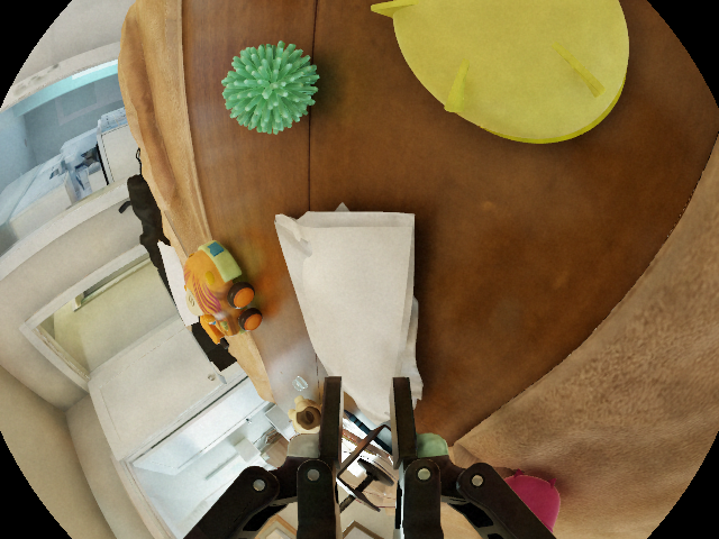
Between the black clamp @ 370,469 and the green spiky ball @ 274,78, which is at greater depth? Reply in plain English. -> Out of the black clamp @ 370,469 and the green spiky ball @ 274,78, the one further from the camera is the black clamp.
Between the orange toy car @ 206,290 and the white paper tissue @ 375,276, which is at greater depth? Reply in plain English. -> Out of the orange toy car @ 206,290 and the white paper tissue @ 375,276, the one further from the camera is the orange toy car.
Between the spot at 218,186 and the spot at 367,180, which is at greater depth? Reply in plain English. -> Out of the spot at 218,186 and the spot at 367,180, the one further from the camera is the spot at 218,186.
